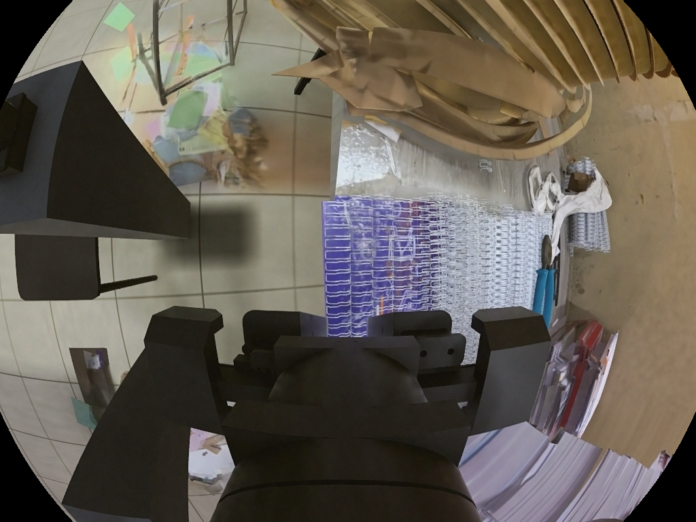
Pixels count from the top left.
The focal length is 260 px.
distance from camera to the spot at (x=442, y=85)?
=> About 224 millimeters
Guess how far the spot at (x=189, y=351) is from the lens.
=> About 85 millimeters
Work out how far the spot at (x=218, y=416) is from the camera's viewpoint.
=> About 88 millimeters
For this image, is the camera closer to the spot at (x=415, y=317) or not, when compared with the white cloth rag seen at (x=595, y=194)? Reply YES or NO.
=> YES
Is the spot at (x=467, y=106) farther from the camera than the spot at (x=237, y=370)? Reply YES or NO.
=> YES
Where along the depth axis is the spot at (x=177, y=341), counting from the camera?
=> About 86 millimeters
Compute the norm of the vector from the white cloth rag seen at (x=595, y=194) to the spot at (x=189, y=351).
=> About 650 millimeters
